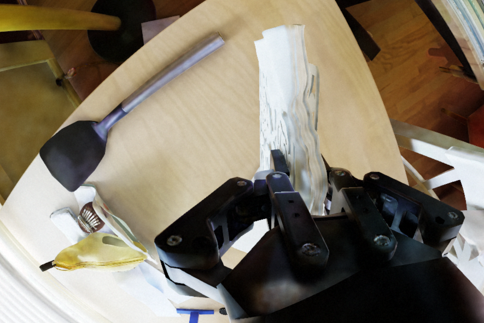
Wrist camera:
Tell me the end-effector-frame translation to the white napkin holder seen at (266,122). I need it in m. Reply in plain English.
Move 0.015 m to the left, 0.013 m up and 0.056 m forward.

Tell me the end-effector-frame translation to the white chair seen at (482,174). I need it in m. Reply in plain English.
Move 0.284 m to the right, 0.049 m down and 0.043 m forward.

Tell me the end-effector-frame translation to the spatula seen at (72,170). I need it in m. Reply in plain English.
Move 0.314 m to the left, 0.082 m down and 0.141 m forward.

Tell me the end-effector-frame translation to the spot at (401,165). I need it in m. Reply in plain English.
Move 0.236 m to the right, 0.098 m down and 0.183 m forward.

